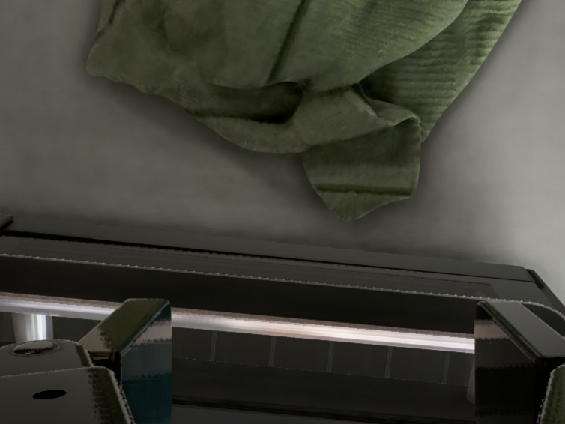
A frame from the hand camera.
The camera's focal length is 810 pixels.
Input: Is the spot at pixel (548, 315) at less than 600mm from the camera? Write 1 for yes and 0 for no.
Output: 1
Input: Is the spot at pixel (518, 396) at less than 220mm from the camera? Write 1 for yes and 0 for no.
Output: 1
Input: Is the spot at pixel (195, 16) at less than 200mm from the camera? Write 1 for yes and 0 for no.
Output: 0
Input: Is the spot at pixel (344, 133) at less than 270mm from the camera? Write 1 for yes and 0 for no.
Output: 0
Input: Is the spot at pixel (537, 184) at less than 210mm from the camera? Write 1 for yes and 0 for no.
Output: 0
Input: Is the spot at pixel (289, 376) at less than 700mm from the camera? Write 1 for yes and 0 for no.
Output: 1
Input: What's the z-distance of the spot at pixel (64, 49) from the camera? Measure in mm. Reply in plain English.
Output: 455mm.
